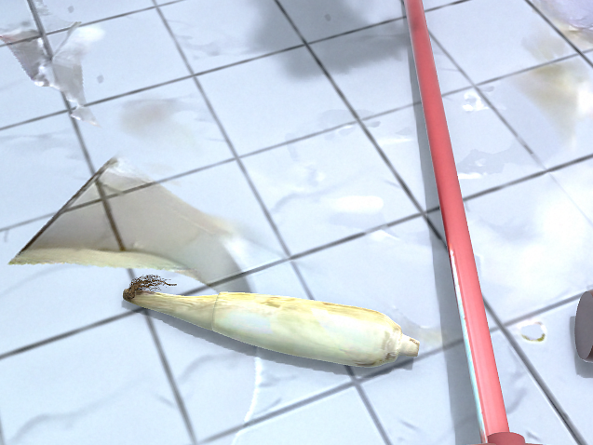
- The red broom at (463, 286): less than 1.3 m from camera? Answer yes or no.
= yes
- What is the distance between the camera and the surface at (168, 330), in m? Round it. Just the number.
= 0.78
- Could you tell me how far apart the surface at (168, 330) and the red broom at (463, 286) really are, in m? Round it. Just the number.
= 0.27
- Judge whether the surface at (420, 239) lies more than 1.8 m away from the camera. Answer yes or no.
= no
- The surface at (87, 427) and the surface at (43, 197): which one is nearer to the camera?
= surface at (87, 427)
